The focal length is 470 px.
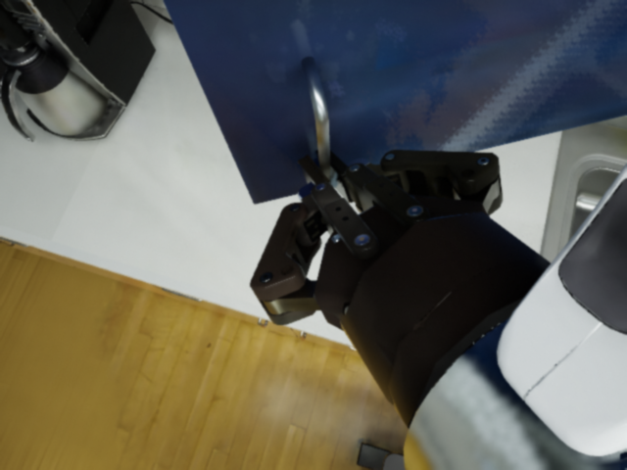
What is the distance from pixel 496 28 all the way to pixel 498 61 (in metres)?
0.03

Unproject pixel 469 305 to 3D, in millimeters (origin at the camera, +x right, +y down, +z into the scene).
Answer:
(44, 20, 134)

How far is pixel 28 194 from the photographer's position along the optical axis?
1.00 meters

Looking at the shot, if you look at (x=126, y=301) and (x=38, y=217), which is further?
(x=126, y=301)

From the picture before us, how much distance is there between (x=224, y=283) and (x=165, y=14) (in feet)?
2.23

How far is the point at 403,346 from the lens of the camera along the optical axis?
0.14 m

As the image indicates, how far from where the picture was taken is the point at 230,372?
5.608ft

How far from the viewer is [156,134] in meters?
1.03

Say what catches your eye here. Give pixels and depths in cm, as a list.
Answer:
- steel coffee carafe (80, 110): 97.4 cm

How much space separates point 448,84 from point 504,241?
5.55 inches

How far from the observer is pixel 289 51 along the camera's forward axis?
209 millimetres

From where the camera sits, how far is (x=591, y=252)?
104mm

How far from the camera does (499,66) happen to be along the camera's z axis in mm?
261

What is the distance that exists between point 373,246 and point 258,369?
5.262ft

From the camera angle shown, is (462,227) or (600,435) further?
(462,227)

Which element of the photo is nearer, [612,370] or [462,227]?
[612,370]

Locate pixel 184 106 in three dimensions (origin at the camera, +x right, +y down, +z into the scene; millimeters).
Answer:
(-287, -287, 1052)

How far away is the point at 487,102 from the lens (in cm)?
29.7
